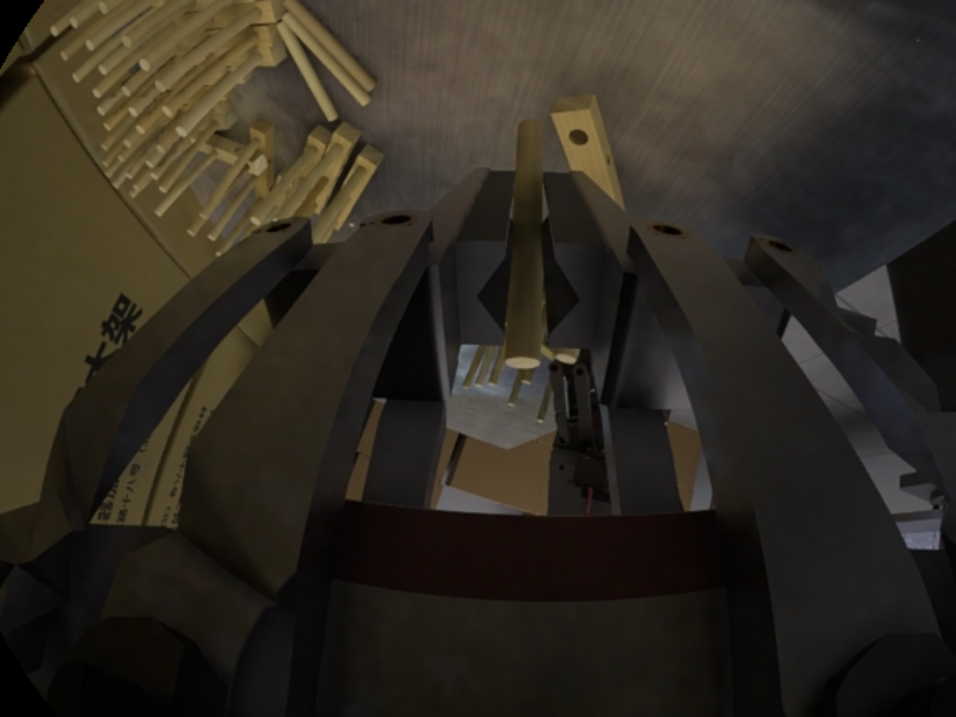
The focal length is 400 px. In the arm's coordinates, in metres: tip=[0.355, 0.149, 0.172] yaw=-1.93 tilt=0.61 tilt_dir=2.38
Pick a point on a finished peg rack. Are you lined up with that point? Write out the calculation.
Finished peg rack: pixel (337, 151)
Where the gripper would land if it went straight down: (600, 37)
Offset right in the image ≈ -0.186 m
Offset up in the image ≈ -0.100 m
Image right, in the arm's axes = (cos(yaw), sin(yaw)) = (cos(-1.93), sin(-1.93)) = (-0.352, -0.936)
Image up, in the arm's axes = (-sin(yaw), cos(yaw)) = (0.936, -0.352)
Move = offset right * image right + offset up * image up = -0.186 * (-0.352, -0.936) + (-0.100) * (0.936, -0.352) = (-0.028, 0.209) m
Goal = tip + move = (0.355, 0.149) + (-0.028, 0.209) = (0.327, 0.358) m
Length of the move = sqrt((-0.028)^2 + 0.209^2) = 0.211 m
Lined up (within 0.02 m)? 0.211 >= 0.02, so no
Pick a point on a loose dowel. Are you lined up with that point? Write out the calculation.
Loose dowel: pixel (313, 29)
Where the gripper would land if it went straight down: (600, 37)
Offset right in the image ≈ -0.179 m
Offset up in the image ≈ 0.003 m
Image right, in the arm's axes = (cos(yaw), sin(yaw)) = (cos(-1.93), sin(-1.93)) = (-0.352, -0.936)
Image up, in the arm's axes = (-sin(yaw), cos(yaw)) = (0.936, -0.352)
Move = offset right * image right + offset up * image up = -0.179 * (-0.352, -0.936) + 0.003 * (0.936, -0.352) = (0.066, 0.166) m
Goal = tip + move = (0.355, 0.149) + (0.066, 0.166) = (0.421, 0.315) m
Length of the move = sqrt(0.066^2 + 0.166^2) = 0.179 m
Lined up (within 0.02 m)? 0.179 >= 0.02, so no
